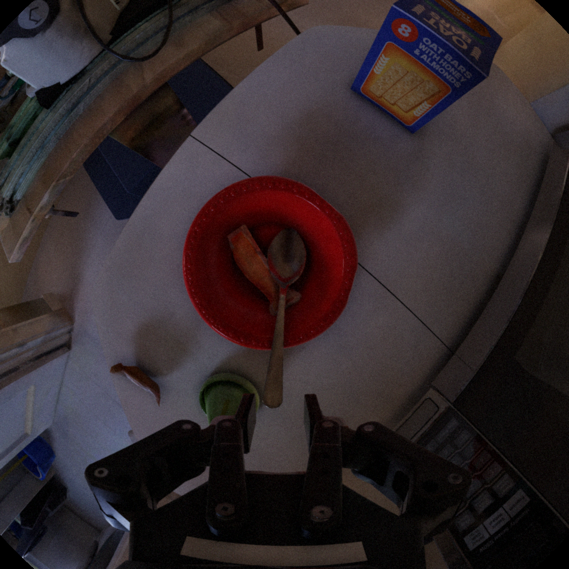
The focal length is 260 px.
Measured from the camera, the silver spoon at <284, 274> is twenty-five centimetres away.
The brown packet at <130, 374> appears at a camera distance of twenty-five centimetres.
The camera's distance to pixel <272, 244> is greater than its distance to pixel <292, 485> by eighteen centimetres.
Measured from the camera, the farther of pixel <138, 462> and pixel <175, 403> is pixel <175, 403>.
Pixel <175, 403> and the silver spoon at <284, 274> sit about twenty-one centimetres from each other.
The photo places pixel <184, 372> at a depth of twenty-eight centimetres.
